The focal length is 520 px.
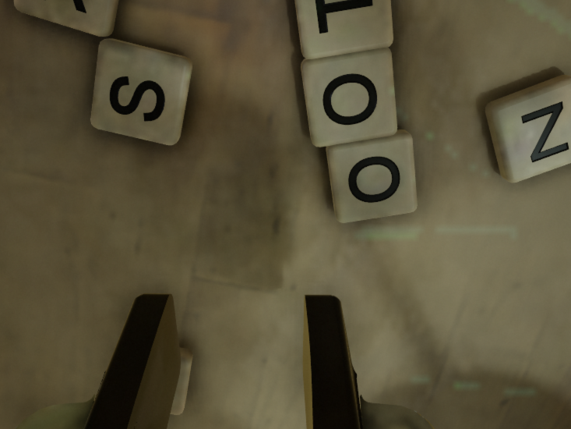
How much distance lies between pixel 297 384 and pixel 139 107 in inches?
3.33

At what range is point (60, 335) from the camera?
136 mm

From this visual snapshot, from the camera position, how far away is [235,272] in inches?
5.14

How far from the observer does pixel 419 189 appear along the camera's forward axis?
124mm

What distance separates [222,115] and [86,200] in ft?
0.128

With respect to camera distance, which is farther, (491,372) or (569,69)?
(491,372)

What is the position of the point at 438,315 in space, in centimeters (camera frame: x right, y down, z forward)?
(4.0, 2.7, 13.6)

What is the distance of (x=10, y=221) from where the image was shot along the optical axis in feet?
0.409

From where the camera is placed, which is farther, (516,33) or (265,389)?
(265,389)

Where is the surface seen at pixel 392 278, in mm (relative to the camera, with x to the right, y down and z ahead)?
(27, 16, 132)

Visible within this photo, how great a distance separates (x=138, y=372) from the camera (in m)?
0.086

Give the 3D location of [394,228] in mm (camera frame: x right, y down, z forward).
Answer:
(27, 4, 127)

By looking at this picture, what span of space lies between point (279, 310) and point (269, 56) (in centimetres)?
6.4

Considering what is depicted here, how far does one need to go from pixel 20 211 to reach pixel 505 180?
0.382ft

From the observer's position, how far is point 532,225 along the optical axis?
5.01 inches

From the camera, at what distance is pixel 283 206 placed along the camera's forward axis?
0.408 ft

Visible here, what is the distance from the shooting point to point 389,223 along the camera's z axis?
0.415 feet

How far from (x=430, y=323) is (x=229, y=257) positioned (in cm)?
5.6

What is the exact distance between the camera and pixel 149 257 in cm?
12.9

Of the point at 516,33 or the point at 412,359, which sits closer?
the point at 516,33

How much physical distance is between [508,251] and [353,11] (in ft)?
0.231
